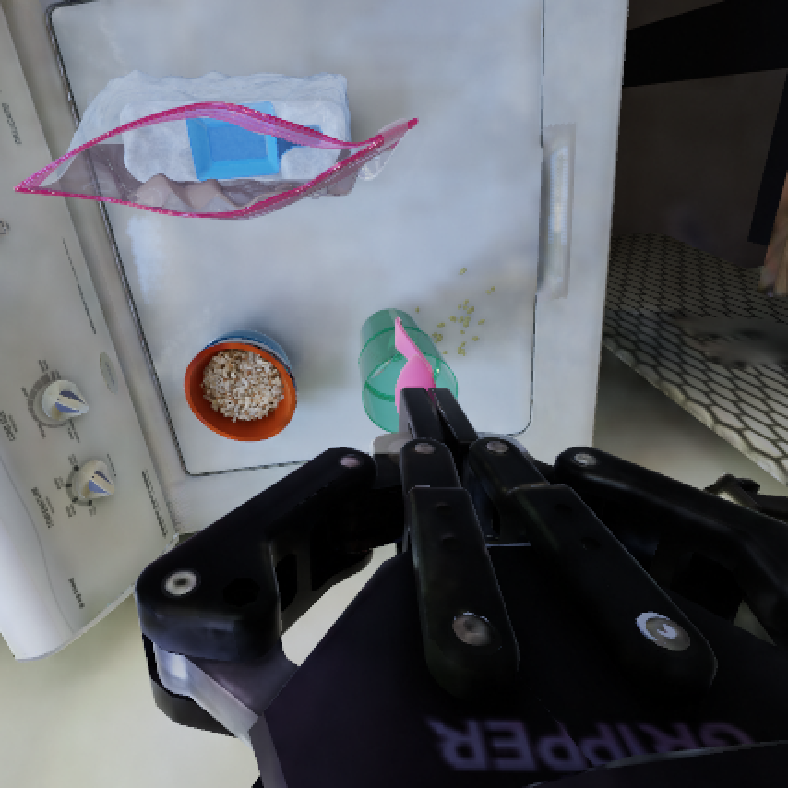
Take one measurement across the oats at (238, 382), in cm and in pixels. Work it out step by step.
Physical span ~ 8.6 cm
Edges: (208, 361), (274, 408)
Span in the image = sqrt((274 - 208)**2 + (408 - 361)**2) = 81 px
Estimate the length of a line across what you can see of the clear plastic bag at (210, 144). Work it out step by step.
Physical span ~ 20.4 cm
Edges: (70, 142), (396, 147)
Span in the image = sqrt((396 - 70)**2 + (147 - 142)**2) = 326 px
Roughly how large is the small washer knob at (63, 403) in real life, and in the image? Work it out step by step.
Physical span ~ 3.6 cm
Edges: (53, 383), (70, 416)
Span in the image = sqrt((70 - 53)**2 + (416 - 383)**2) = 37 px
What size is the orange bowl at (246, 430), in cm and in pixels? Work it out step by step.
Physical span ~ 11.3 cm
Edges: (184, 392), (294, 392)
Span in the image = 294 - 184 = 110 px
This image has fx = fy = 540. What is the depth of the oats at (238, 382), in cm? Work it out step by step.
Distance from the camera = focal length * physical span / span in the image = 540 * 8.6 / 81 = 57.3 cm
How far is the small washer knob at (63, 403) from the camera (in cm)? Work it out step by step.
Distance from the camera = focal length * physical span / span in the image = 540 * 3.6 / 37 = 52.5 cm
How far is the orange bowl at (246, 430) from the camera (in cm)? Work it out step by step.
Distance from the camera = focal length * physical span / span in the image = 540 * 11.3 / 110 = 55.5 cm
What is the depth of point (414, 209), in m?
0.546
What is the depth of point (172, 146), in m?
0.494
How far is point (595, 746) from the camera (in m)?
0.064
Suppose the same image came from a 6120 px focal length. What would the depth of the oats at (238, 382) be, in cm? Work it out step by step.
Distance from the camera = focal length * physical span / span in the image = 6120 * 8.6 / 81 = 649.8 cm
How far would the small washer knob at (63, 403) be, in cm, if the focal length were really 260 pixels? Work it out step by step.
Distance from the camera = focal length * physical span / span in the image = 260 * 3.6 / 37 = 25.3 cm
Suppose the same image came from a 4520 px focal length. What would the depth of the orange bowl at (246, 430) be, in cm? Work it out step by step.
Distance from the camera = focal length * physical span / span in the image = 4520 * 11.3 / 110 = 464.3 cm
